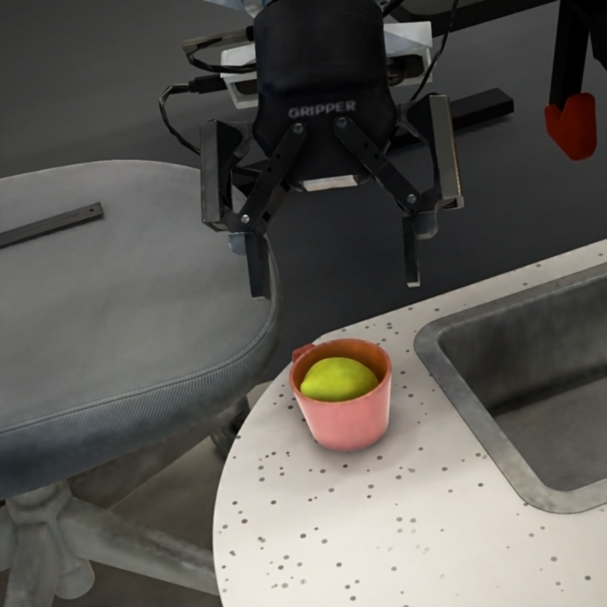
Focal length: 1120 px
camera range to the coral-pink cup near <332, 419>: 61.5 centimeters
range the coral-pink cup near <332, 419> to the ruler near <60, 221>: 57.2 centimeters
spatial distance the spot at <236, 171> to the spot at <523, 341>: 21.6 centimeters
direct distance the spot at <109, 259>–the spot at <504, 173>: 107.7 centimeters
